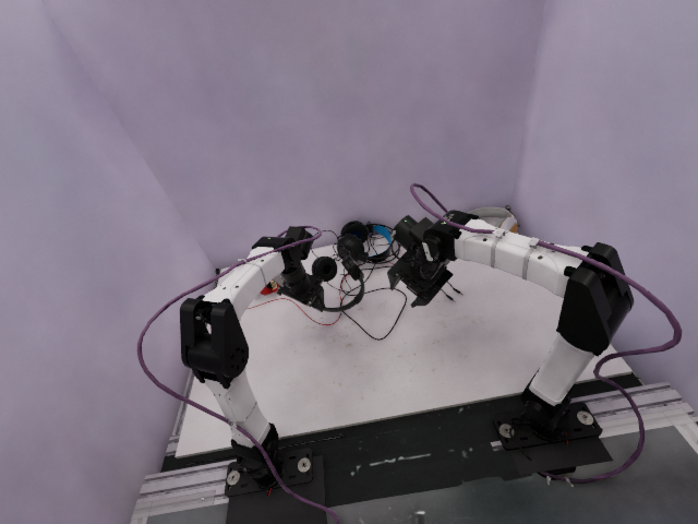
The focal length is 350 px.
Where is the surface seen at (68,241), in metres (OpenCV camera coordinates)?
(-0.609, -0.044, 0.747)

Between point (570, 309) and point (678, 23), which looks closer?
point (570, 309)

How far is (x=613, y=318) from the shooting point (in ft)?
1.598

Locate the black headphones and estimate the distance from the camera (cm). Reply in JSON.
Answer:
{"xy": [354, 270], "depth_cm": 97.4}

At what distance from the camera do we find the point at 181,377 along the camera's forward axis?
1.052 metres

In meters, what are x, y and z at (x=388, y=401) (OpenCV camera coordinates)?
(0.097, 0.342, 0.872)

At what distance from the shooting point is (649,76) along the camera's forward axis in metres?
0.718

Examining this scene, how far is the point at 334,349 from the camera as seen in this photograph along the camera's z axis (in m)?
1.012

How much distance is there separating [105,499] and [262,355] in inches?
18.15

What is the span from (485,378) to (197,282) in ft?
3.212

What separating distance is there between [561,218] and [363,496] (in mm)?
921

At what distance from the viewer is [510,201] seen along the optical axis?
4.458 ft

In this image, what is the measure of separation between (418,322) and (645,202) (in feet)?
1.927

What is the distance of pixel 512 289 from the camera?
1.063 meters

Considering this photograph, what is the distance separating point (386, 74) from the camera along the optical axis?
96.9 centimetres

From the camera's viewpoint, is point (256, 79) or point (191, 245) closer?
point (256, 79)

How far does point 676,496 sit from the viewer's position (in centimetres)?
65.0
